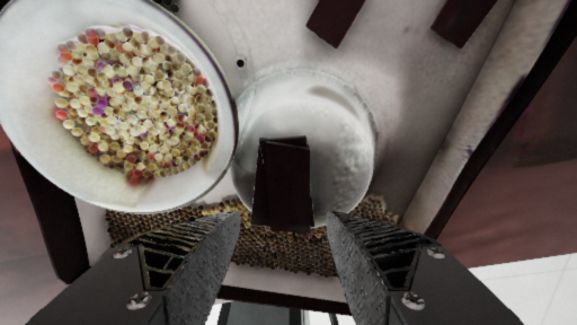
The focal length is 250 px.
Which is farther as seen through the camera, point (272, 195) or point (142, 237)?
point (272, 195)

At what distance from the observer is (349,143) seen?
0.426ft

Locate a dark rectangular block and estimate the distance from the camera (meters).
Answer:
[289,213], 0.137 meters

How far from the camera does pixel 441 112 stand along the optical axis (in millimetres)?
160

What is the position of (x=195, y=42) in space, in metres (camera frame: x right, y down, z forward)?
(-0.039, -0.050, 0.103)

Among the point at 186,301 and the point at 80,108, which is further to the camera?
the point at 80,108

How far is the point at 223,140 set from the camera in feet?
0.41

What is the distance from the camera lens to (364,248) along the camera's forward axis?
0.246 feet

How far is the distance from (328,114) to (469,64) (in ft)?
0.32

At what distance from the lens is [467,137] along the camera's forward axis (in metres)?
0.15

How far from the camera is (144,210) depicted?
0.14 m

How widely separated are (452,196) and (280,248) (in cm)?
13.4

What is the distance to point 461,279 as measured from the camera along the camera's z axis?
61 millimetres

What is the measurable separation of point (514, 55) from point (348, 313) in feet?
0.67

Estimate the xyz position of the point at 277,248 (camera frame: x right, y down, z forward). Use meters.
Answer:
(-0.009, 0.072, 0.207)

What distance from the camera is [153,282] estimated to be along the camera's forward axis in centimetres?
6.5

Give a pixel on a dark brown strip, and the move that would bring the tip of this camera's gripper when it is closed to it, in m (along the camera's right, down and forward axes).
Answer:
(338,22), offset (0.030, -0.106, 0.007)

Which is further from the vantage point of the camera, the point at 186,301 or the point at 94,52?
the point at 94,52

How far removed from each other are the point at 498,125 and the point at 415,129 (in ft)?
0.14
